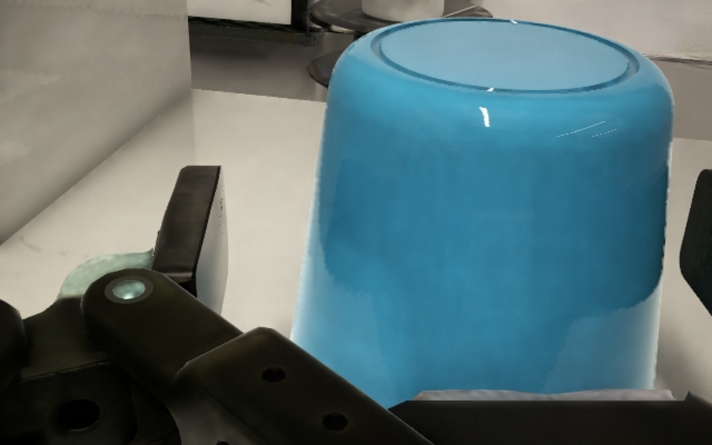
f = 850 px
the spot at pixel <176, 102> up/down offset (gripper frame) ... 57 millimetres down.
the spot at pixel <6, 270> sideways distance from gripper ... 113 millimetres to the left.
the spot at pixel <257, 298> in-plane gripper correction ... 43 millimetres to the left, 54 millimetres down.
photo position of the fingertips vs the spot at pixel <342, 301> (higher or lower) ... Higher.
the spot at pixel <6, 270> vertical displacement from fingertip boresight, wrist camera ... 52 millimetres down.
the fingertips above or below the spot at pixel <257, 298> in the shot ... Above.
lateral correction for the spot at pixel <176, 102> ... Left.
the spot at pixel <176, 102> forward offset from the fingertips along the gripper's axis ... 196 millimetres.
